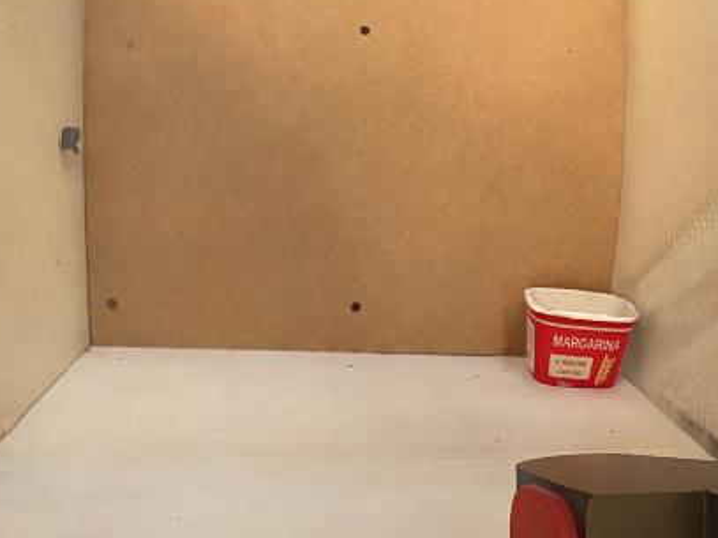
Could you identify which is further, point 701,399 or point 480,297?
point 480,297

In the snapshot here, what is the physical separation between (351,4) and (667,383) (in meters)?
0.518

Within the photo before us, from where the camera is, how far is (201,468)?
498 millimetres

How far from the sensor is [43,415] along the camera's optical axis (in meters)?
0.570

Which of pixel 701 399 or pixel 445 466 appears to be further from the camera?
pixel 701 399

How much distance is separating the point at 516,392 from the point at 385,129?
12.41 inches

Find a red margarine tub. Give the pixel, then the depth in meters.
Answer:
(570,330), 0.704 meters

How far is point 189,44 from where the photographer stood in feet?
2.358

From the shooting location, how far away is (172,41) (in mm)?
716

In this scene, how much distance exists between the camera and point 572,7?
74.2 centimetres

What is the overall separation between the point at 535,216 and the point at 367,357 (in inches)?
10.09

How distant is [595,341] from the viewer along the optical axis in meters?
0.707

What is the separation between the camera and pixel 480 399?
67.7 cm

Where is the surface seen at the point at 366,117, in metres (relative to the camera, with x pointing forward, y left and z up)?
(0.752, -0.010, 0.167)

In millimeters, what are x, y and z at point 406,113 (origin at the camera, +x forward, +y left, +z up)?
(755, -55, 172)

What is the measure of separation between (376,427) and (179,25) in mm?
475

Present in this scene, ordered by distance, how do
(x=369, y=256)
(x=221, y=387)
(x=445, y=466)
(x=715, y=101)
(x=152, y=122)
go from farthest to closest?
(x=369, y=256)
(x=152, y=122)
(x=221, y=387)
(x=715, y=101)
(x=445, y=466)

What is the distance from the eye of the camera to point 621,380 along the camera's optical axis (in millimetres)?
757
